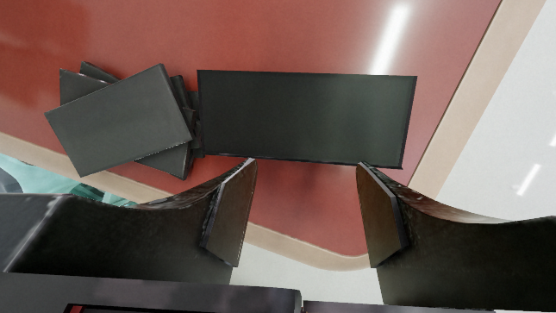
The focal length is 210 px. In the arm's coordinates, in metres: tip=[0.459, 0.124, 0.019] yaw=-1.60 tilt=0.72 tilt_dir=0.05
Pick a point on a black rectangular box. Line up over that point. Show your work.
Black rectangular box: at (365, 115)
Spot straight below the gripper: (308, 146)
Gap right in the picture ≈ 0.045 m
Gap up in the picture ≈ 0.027 m
Picture right, in the arm's axes = (cos(yaw), sin(yaw)) = (cos(-1.60), sin(-1.60)) = (-0.029, -1.000)
Picture up, in the arm's axes = (-sin(yaw), cos(yaw)) = (1.000, -0.029)
Move = gap right × picture right + gap up × picture up = 0.045 × (-0.029, -1.000) + 0.027 × (1.000, -0.029) = (0.026, -0.046) m
Target = tip + move = (0.459, 0.124) + (0.026, -0.046) = (0.485, 0.078) m
Distance to move = √(0.026² + (-0.046)²) = 0.053 m
Already lined up (within 0.02 m)? 0.053 ≥ 0.02, so no
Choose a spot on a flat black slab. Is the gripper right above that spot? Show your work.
Flat black slab: at (128, 115)
Spot straight below the gripper: (308, 146)
Gap right in the picture ≈ -0.213 m
Gap up in the picture ≈ 0.021 m
Picture right, in the arm's axes = (cos(yaw), sin(yaw)) = (cos(-1.60), sin(-1.60)) = (-0.029, -1.000)
Picture up, in the arm's axes = (-sin(yaw), cos(yaw)) = (1.000, -0.029)
Move = gap right × picture right + gap up × picture up = -0.213 × (-0.029, -1.000) + 0.021 × (1.000, -0.029) = (0.027, 0.212) m
Target = tip + move = (0.459, 0.124) + (0.027, 0.212) = (0.486, 0.336) m
Distance to move = √(0.027² + 0.212²) = 0.214 m
Lined up (within 0.02 m)? 0.214 ≥ 0.02, so no
